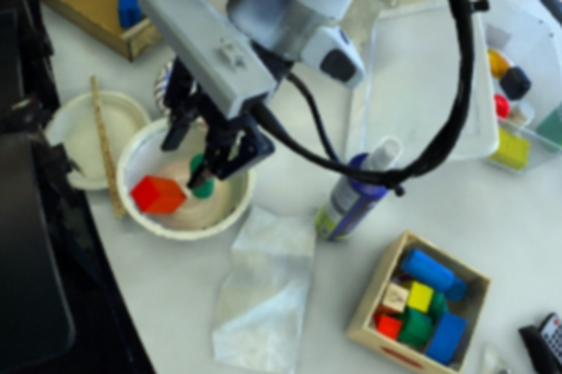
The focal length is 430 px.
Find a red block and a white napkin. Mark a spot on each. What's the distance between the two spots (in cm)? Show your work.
Red block: pixel (171, 193), depth ≈ 46.6 cm
White napkin: pixel (251, 315), depth ≈ 45.3 cm
Difference in the image plane ≈ 16.0 cm
Depth difference = 46.6 - 45.3 = 1.3 cm
Straight-line distance = √(difference in the image plane² + depth difference²) = √(16.0² + 1.3²) = 16.1 cm
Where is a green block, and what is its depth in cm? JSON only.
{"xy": [416, 329], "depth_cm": 44.3}
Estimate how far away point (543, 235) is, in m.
0.591
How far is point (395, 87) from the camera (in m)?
0.608
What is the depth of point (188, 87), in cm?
43.9
